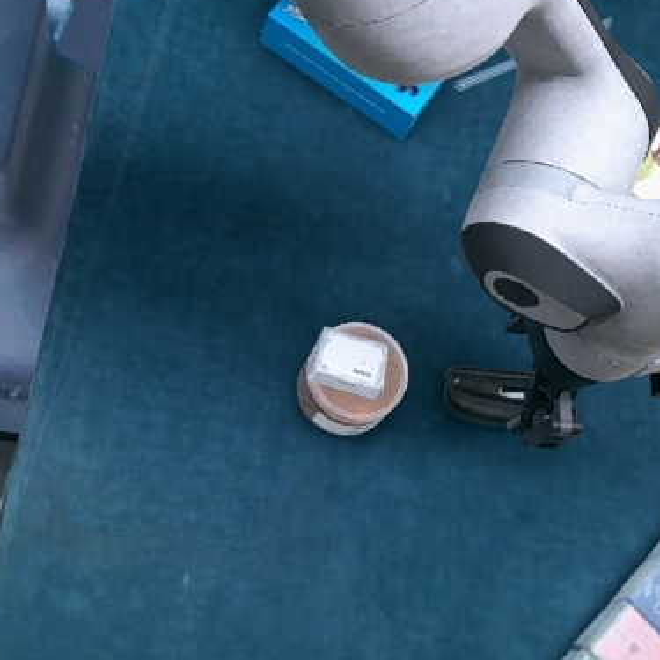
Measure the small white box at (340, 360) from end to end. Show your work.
Physical span ≈ 6.1 cm
Edge pixels: (313, 352), (385, 373)
Apparent span = √((385 − 313)² + (373 − 352)²) = 75 px
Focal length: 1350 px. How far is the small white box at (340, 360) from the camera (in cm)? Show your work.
Distance = focal length × physical span / apparent span = 1350 × 6.1 / 75 = 109.8 cm
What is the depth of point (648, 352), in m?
0.91
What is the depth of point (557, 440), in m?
1.04
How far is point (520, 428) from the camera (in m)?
1.10
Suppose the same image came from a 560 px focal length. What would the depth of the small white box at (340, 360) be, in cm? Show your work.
Distance = focal length × physical span / apparent span = 560 × 6.1 / 75 = 45.5 cm
